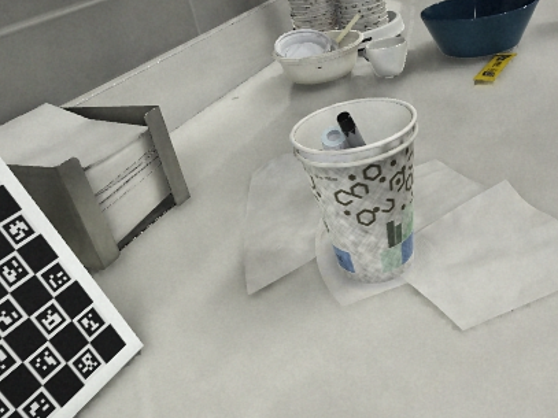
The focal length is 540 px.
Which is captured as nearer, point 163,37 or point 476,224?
point 476,224

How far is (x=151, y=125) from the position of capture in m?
0.558

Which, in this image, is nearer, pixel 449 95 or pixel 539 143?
pixel 539 143

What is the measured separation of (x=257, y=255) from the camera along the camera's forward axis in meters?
0.472

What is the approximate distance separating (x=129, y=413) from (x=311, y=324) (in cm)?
13.8

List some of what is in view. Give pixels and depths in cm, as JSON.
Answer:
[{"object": "paper cup", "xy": [379, 136], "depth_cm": 41.8}, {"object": "paper napkin", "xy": [291, 217], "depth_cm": 52.2}, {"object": "white napkin", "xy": [481, 241], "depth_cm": 42.0}, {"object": "blue bowl", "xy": [483, 30], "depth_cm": 77.9}, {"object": "paper cups", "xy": [359, 218], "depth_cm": 37.7}]

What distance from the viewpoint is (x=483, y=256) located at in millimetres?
407

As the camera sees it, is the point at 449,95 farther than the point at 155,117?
Yes

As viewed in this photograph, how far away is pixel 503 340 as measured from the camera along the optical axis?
1.110 ft

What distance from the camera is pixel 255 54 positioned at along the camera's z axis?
40.16 inches

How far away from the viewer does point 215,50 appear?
0.917m

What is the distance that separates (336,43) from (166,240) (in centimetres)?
50.6

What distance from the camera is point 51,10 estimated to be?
0.668 meters

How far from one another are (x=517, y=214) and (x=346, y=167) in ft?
0.551

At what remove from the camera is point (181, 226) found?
1.849 feet

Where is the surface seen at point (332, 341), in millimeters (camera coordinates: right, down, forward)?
(37, 92, 371)

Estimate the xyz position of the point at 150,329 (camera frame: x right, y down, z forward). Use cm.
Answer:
(-10.2, 9.6, 42.7)

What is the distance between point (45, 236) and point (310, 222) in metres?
0.231
